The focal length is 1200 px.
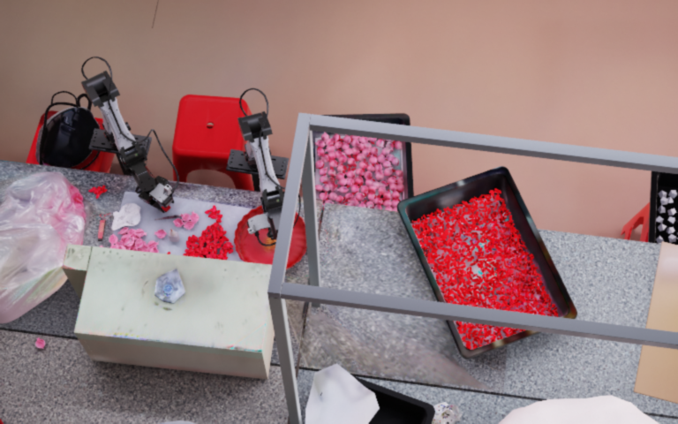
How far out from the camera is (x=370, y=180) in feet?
14.61

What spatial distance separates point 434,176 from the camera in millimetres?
5030

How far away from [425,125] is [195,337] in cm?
181.4

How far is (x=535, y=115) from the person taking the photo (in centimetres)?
514.6

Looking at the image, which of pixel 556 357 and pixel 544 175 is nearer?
pixel 556 357

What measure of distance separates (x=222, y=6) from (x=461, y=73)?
43.76 inches

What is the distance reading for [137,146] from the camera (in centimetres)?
399.0

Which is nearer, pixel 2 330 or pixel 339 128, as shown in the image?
pixel 339 128

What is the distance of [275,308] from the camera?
277.9cm

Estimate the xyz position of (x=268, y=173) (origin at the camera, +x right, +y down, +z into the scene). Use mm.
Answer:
(-224, -122, 3841)

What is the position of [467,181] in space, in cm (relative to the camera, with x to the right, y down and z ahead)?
(43.5, -10.3, 407.7)

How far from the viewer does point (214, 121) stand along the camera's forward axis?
4616 mm

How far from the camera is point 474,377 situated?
12.884 feet

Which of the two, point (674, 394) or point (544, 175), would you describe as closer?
point (674, 394)

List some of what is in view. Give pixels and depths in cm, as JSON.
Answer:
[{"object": "white paper sheet", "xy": [166, 224], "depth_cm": 415.9}, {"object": "black bag", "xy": [54, 137], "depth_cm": 448.8}, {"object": "pale green box", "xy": [146, 334], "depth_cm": 369.7}]

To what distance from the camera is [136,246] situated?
4.09 metres

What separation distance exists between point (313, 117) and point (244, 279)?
1024 mm

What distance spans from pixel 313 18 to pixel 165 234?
5.300ft
